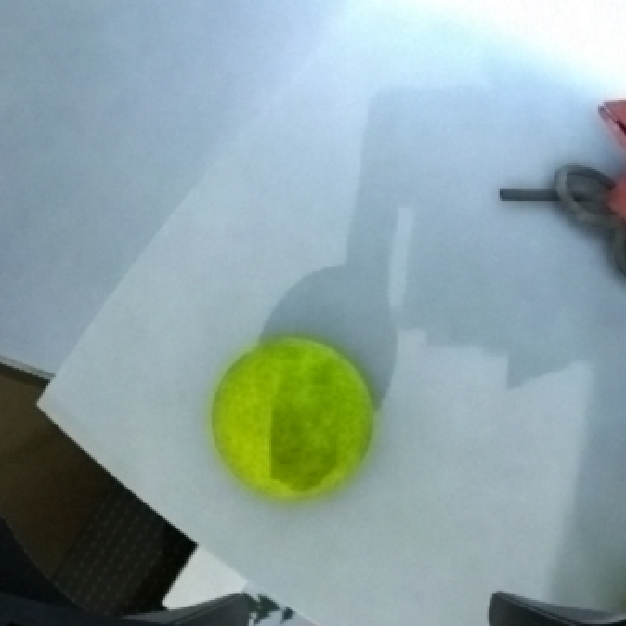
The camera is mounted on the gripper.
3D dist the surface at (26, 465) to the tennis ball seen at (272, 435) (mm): 679
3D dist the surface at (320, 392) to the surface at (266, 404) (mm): 19
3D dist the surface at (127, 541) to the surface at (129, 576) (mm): 73
